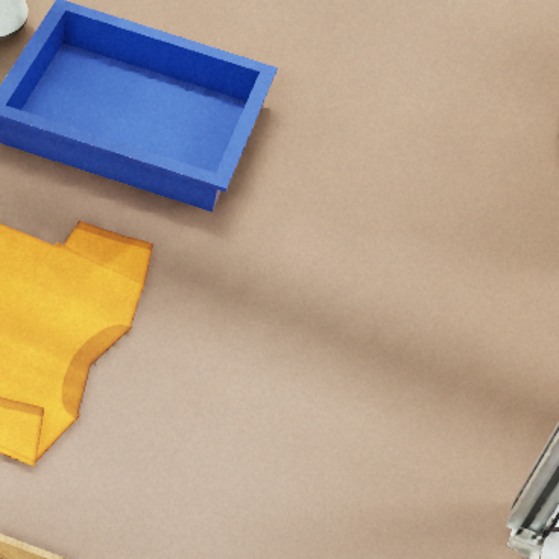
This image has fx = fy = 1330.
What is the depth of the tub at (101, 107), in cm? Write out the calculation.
True size ≈ 35.0 cm
Edges: (13, 64), (247, 140)
Apparent size = sqrt((247 - 13)^2 + (140 - 64)^2) = 246 px
Depth = focal length * true size / apparent size = 1330 * 35.0 / 246 = 189.2 cm
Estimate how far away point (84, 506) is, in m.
1.515
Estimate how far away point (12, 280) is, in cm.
171.0
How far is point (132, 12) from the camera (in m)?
2.120
